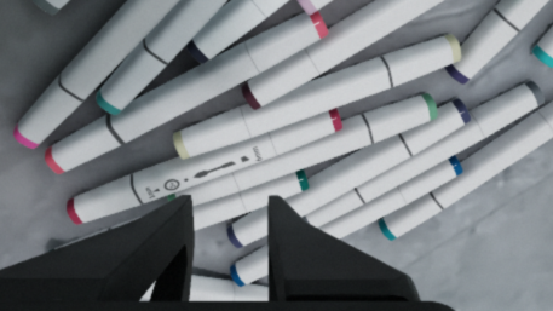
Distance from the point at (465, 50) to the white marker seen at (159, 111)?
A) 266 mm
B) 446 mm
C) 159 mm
C) 159 mm
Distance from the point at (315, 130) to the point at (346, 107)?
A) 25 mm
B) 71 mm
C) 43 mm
A) 25 mm
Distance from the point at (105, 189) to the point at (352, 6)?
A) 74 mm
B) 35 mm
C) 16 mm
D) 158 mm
D) 158 mm
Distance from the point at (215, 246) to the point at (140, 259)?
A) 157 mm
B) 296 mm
B) 296 mm
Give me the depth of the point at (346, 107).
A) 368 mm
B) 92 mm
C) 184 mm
A) 368 mm
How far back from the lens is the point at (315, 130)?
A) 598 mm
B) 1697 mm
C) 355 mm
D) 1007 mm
C) 355 mm
